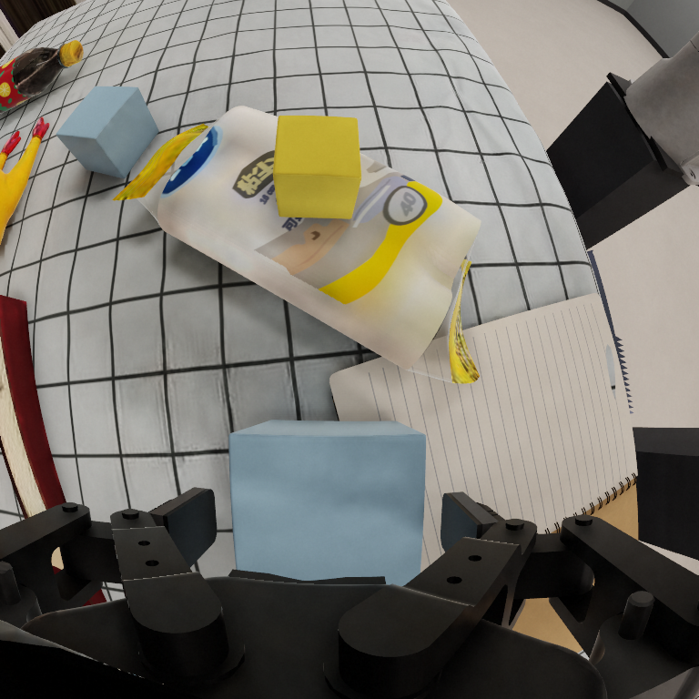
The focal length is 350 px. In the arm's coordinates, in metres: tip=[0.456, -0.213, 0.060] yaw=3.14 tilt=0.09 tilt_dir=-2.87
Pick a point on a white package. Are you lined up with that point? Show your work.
White package: pixel (425, 237)
Spot straight below the gripper: (324, 482)
Error right in the picture ≈ 0.048 m
Error up in the picture ≈ 0.122 m
Picture right, in the arm's axes = (cos(yaw), sin(yaw)) = (cos(3.14), sin(3.14)) = (-1.000, 0.002)
Picture up, in the arm's axes = (-sin(yaw), cos(yaw)) = (-0.002, -1.000)
Move = error right × picture right + error up × picture up = 0.048 × (-1.000, 0.002) + 0.122 × (-0.002, -1.000) = (-0.048, -0.122) m
New position = tip + move = (0.456, -0.213) + (-0.048, -0.122) = (0.408, -0.335) m
Distance to move = √((-0.048)² + (-0.122)²) = 0.131 m
Lined up (within 0.02 m)? 0.131 ≥ 0.02, so no
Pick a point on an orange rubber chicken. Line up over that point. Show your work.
Orange rubber chicken: pixel (14, 194)
Spot straight below the gripper: (324, 482)
Error right in the picture ≈ -0.269 m
Error up in the picture ≈ 0.200 m
Picture right, in the arm's axes = (cos(yaw), sin(yaw)) = (cos(3.14), sin(3.14)) = (-1.000, 0.002)
Picture up, in the arm's axes = (-sin(yaw), cos(yaw)) = (-0.002, -1.000)
Move = error right × picture right + error up × picture up = -0.269 × (-1.000, 0.002) + 0.200 × (-0.002, -1.000) = (0.269, -0.201) m
New position = tip + move = (0.456, -0.213) + (0.269, -0.201) = (0.725, -0.414) m
Distance to move = √(0.269² + (-0.201)²) = 0.336 m
Already lined up (within 0.02 m)? 0.336 ≥ 0.02, so no
